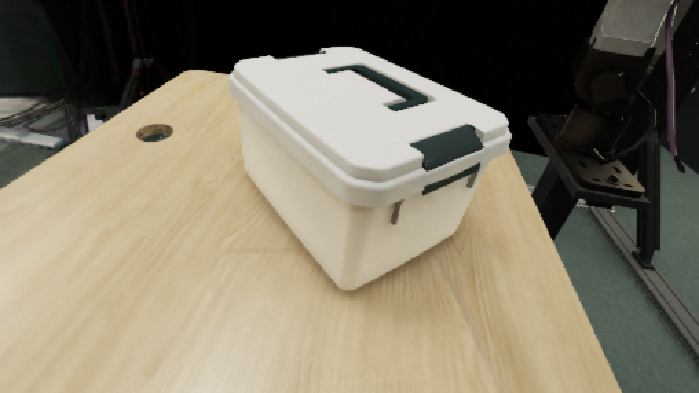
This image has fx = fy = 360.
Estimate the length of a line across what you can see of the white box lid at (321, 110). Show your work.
Real size ~ 23.5 cm
Endpoints: (233, 71), (465, 175)
Apparent size = sqrt((465 - 233)**2 + (175 - 71)**2) = 254 px
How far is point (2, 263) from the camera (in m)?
0.32
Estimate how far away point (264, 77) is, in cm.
34.9
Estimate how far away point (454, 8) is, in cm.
151.1
